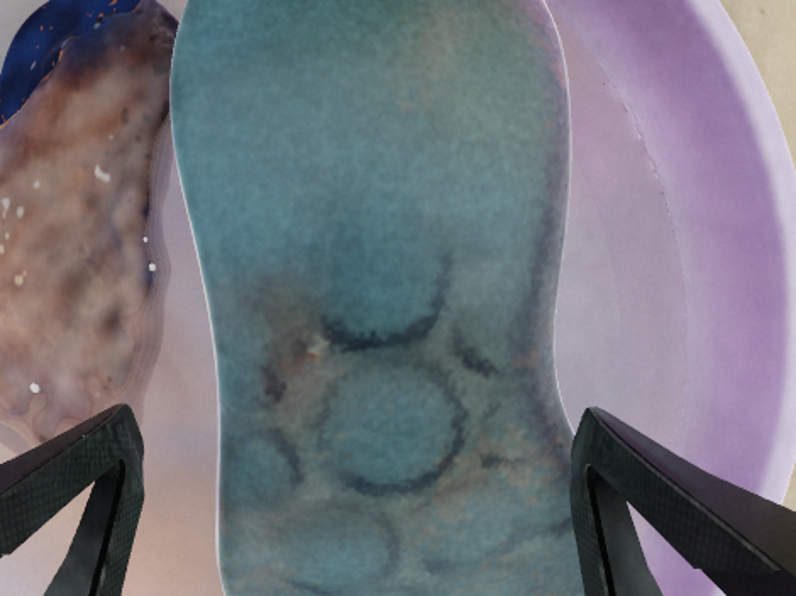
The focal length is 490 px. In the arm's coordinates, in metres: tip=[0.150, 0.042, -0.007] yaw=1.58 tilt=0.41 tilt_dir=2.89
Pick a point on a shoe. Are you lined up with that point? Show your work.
Shoe: pixel (400, 302)
Spot straight below the gripper: (347, 423)
Error right in the picture ≈ 0.012 m
Error up in the picture ≈ 0.028 m
Picture right, in the arm's axes = (cos(yaw), sin(yaw)) = (cos(1.58), sin(1.58)) = (-0.009, 1.000)
Picture up, in the arm's axes = (-sin(yaw), cos(yaw)) = (-1.000, -0.009)
Move = error right · picture right + error up · picture up = 0.012 · (-0.009, 1.000) + 0.028 · (-1.000, -0.009) = (-0.028, 0.012) m
New position = tip + move = (0.150, 0.042) + (-0.028, 0.012) = (0.122, 0.054) m
Length of the move = √((-0.028)² + 0.012²) = 0.030 m
Lined up (within 0.02 m)? 0.030 ≥ 0.02, so no
